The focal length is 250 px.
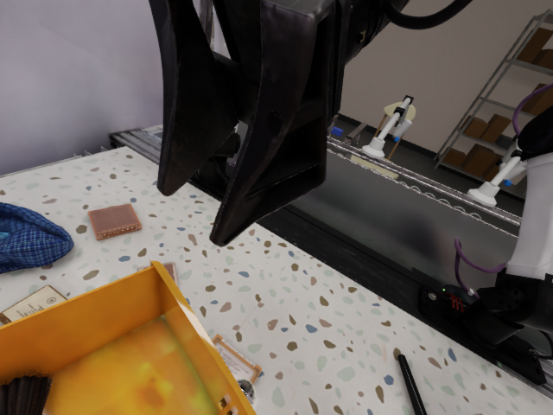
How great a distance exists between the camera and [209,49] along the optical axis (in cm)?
14.3

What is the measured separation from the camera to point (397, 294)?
47.0 centimetres

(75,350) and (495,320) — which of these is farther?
(495,320)

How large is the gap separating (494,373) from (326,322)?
0.280 metres

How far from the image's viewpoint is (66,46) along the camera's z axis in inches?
19.24

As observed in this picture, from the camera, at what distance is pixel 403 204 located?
759 mm

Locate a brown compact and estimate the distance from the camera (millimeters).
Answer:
(119, 215), 435 millimeters

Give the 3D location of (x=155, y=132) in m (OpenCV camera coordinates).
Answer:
(-0.346, -0.215, 0.716)

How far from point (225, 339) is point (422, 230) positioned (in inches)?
22.93

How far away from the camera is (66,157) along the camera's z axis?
1.913 feet

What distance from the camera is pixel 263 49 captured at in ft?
0.300

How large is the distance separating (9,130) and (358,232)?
73.9 centimetres

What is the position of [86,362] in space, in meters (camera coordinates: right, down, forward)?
(-0.149, 0.122, 0.196)

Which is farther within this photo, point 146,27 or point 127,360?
point 146,27

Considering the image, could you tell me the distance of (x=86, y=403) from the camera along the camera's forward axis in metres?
0.178

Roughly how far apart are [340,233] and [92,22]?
26.77 inches

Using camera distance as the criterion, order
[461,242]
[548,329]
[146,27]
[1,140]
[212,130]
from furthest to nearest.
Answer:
[461,242] → [146,27] → [1,140] → [548,329] → [212,130]

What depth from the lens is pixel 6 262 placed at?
323mm
